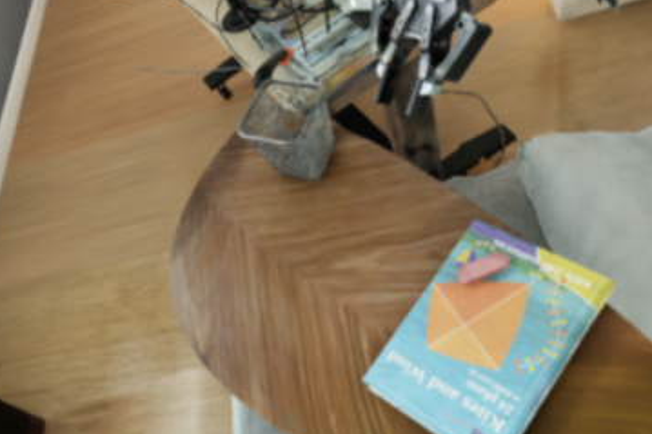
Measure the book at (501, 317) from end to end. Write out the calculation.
True span ~ 23.6 cm
Edge pixels: (427, 430), (546, 250)
Span in pixels = sqrt((546 - 427)**2 + (430 - 250)**2) = 216 px
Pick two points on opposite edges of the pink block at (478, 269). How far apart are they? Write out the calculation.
True span ~ 5.8 cm
Edge pixels: (457, 278), (508, 257)
Span in pixels = sqrt((508 - 457)**2 + (278 - 257)**2) = 55 px
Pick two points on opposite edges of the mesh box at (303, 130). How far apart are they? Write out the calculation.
True span ~ 13.7 cm
Edge pixels: (250, 104), (335, 146)
Span in pixels = sqrt((335 - 250)**2 + (146 - 104)**2) = 95 px
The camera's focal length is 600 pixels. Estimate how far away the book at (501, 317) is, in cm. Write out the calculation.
Distance from the camera = focal length * true span / span in pixels = 600 * 23.6 / 216 = 65.6 cm
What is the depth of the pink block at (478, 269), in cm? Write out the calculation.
Distance from the camera = focal length * true span / span in pixels = 600 * 5.8 / 55 = 63.3 cm
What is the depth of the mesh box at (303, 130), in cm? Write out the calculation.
Distance from the camera = focal length * true span / span in pixels = 600 * 13.7 / 95 = 86.5 cm
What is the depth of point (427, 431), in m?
0.65
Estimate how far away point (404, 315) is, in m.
0.72
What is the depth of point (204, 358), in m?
0.79
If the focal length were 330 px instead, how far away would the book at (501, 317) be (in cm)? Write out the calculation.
Distance from the camera = focal length * true span / span in pixels = 330 * 23.6 / 216 = 36.1 cm
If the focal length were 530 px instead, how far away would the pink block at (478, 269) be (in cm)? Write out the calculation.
Distance from the camera = focal length * true span / span in pixels = 530 * 5.8 / 55 = 55.9 cm
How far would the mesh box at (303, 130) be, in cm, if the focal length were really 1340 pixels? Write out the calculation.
Distance from the camera = focal length * true span / span in pixels = 1340 * 13.7 / 95 = 193.2 cm
